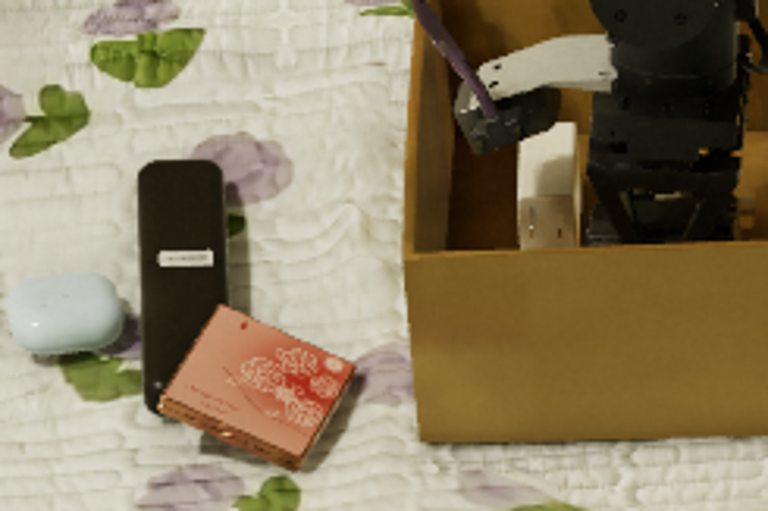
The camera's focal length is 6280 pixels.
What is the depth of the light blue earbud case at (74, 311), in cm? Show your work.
Real size ~ 5.1 cm
Endpoints: (9, 319), (121, 306)
Size in pixels = sqrt((121 - 9)**2 + (319 - 306)**2) = 113 px
Distance from the camera = focal length * real size / size in pixels = 6280 * 5.1 / 113 = 283.4 cm
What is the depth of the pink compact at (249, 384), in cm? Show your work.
Real size ~ 7.1 cm
Endpoints: (185, 355), (328, 420)
Size in pixels = sqrt((328 - 185)**2 + (420 - 355)**2) = 157 px
Distance from the camera = focal length * real size / size in pixels = 6280 * 7.1 / 157 = 284.0 cm
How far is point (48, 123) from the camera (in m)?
2.994
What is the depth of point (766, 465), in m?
2.807
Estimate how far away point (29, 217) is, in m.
2.958
